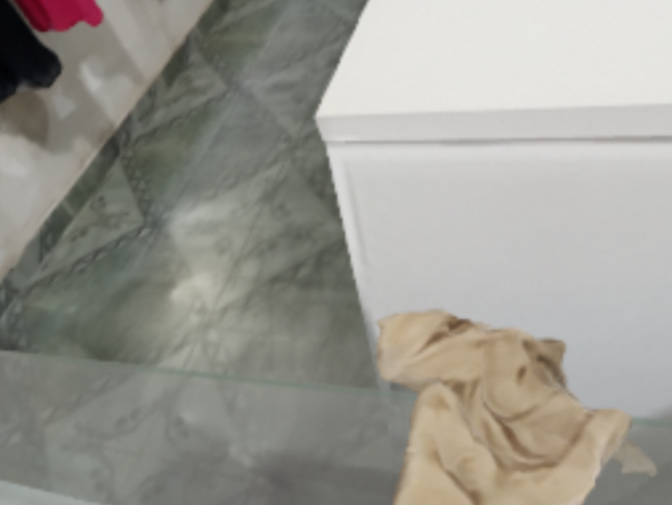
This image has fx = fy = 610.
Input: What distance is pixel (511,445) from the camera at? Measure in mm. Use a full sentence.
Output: The z-distance from the camera to pixel (511,445) is 216 mm.
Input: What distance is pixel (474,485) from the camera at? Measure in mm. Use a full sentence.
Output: The z-distance from the camera to pixel (474,485) is 198 mm.
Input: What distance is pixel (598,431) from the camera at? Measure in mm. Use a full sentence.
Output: The z-distance from the camera to pixel (598,431) is 229 mm.
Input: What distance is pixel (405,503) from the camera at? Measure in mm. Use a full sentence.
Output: The z-distance from the camera to pixel (405,503) is 185 mm.
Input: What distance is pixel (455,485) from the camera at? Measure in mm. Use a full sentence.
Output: The z-distance from the camera to pixel (455,485) is 190 mm.
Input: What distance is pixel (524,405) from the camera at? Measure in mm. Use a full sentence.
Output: The z-distance from the camera to pixel (524,405) is 234 mm.
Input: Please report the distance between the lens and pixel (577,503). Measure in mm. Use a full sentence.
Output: Relative to the camera, pixel (577,503) sits at a depth of 201 mm.
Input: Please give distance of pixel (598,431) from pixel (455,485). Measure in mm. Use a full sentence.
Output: Pixel (598,431) and pixel (455,485) are 72 mm apart.
